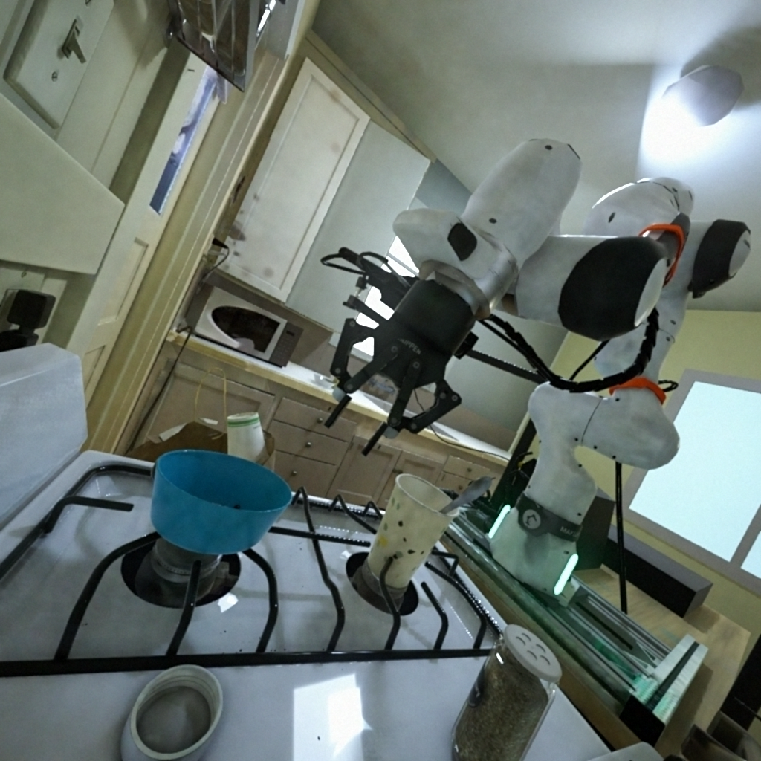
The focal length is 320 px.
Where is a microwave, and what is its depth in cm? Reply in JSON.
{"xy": [221, 312], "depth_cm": 149.7}
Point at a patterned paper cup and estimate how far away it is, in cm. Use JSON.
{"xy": [412, 532], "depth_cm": 36.5}
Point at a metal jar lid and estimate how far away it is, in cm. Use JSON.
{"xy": [172, 707], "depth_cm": 18.1}
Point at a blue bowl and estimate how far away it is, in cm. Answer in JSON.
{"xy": [189, 472], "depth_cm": 32.1}
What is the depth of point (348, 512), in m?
0.433
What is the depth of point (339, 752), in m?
0.196
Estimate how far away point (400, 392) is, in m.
0.302
